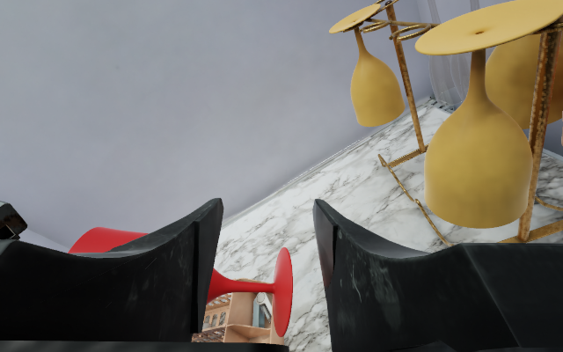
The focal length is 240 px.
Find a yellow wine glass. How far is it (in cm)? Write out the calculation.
Pixel: (467, 166)
Opposite edges: (453, 224), (493, 5)
Size in the image = √((493 − 453)² + (224 − 5)²) = 223 px
Physical size ≈ 18.0 cm
Distance = focal length × physical size / size in the image = 240 × 18.0 / 223 = 19.4 cm
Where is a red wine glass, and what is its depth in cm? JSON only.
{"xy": [223, 288], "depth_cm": 21.0}
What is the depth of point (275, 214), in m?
0.69
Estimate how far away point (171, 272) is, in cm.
8.5
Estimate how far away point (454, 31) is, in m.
0.18
